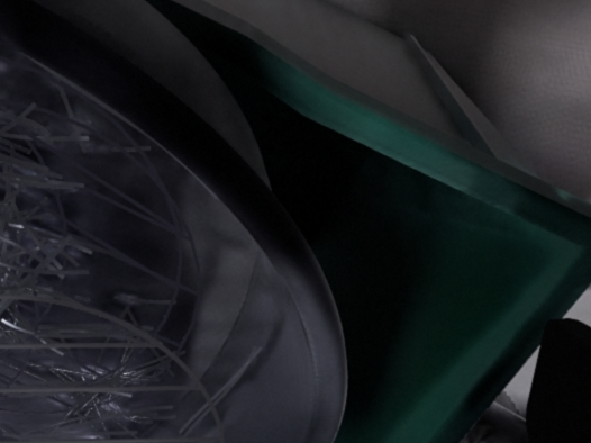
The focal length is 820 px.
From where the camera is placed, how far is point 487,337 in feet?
1.484

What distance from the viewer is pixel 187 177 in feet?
1.312

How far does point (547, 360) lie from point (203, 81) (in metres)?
0.270

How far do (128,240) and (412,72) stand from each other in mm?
256

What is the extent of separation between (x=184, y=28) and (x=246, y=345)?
181 millimetres

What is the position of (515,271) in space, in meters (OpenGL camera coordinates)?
(0.120, -0.027, -0.449)

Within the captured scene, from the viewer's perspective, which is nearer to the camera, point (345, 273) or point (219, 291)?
point (219, 291)

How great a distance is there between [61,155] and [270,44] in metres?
0.107

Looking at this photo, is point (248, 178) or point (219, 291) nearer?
point (248, 178)

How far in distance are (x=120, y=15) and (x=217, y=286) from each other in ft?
0.590

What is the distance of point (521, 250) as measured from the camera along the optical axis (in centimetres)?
45.1

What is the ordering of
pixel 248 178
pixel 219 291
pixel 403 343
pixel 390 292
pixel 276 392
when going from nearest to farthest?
pixel 248 178 < pixel 276 392 < pixel 219 291 < pixel 403 343 < pixel 390 292

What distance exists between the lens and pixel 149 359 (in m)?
0.461

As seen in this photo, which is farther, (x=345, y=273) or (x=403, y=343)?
(x=345, y=273)

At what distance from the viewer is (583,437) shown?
7.2cm

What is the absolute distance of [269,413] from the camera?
1.373 ft

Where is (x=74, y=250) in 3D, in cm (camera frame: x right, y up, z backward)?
(-10.8, -1.4, -39.5)

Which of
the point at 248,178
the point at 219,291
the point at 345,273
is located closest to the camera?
the point at 248,178

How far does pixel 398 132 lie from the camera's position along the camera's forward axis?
368 millimetres

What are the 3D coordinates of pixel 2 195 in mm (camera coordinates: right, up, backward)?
(-136, 12, -375)

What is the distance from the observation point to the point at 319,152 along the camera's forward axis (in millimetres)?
721

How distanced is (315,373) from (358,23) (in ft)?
1.240

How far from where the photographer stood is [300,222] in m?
0.757
